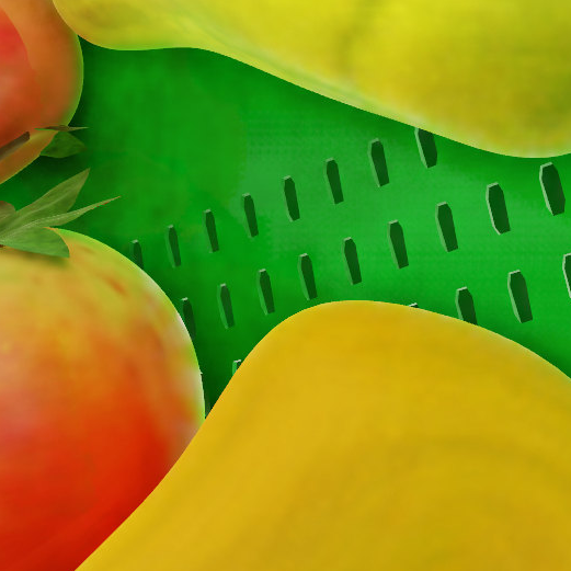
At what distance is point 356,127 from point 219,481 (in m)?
0.070

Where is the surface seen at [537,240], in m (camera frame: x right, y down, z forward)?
(0.031, -0.005, 0.117)

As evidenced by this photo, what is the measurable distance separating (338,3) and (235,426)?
3.4 cm

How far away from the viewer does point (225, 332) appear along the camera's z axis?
0.458ft

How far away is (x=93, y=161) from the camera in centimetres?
15.6

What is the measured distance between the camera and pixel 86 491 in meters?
0.101

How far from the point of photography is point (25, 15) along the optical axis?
0.133 meters

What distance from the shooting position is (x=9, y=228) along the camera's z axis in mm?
124

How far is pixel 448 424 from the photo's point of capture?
0.080 meters

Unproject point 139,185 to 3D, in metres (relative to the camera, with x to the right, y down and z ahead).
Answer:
(-0.022, -0.015, 0.151)

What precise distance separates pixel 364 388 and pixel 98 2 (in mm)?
67

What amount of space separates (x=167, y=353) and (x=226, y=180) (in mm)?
38

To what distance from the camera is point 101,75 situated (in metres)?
0.157

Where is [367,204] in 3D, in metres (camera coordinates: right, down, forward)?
(0.011, -0.011, 0.130)

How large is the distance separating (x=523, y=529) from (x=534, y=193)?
5.1cm

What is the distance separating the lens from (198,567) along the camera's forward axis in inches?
2.73

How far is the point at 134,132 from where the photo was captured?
152 mm
